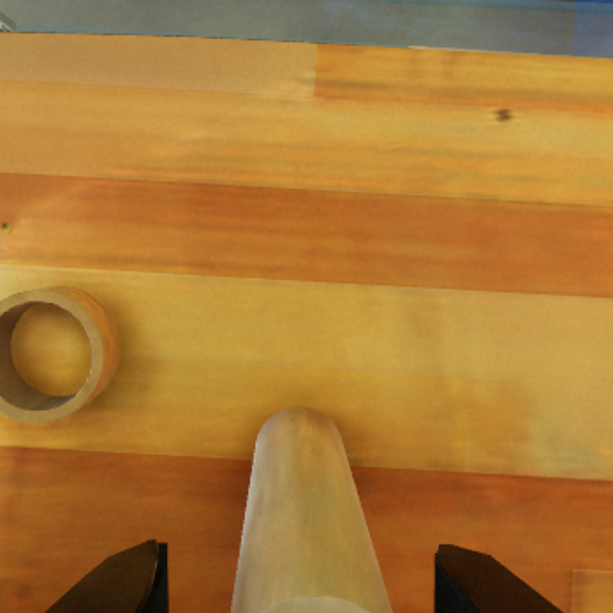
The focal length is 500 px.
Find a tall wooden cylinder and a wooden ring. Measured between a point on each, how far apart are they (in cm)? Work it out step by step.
Tall wooden cylinder: at (314, 569), depth ≈ 8.0 cm
Wooden ring: at (101, 328), depth ≈ 15.1 cm
Difference in the image plane ≈ 6.6 cm
Depth difference = 15.1 - 8.0 = 7.1 cm
Distance = √(difference in the image plane² + depth difference²) = √(6.6² + 7.1²) = 9.7 cm
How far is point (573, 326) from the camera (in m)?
0.165
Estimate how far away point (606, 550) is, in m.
0.164
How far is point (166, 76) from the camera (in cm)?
16.6
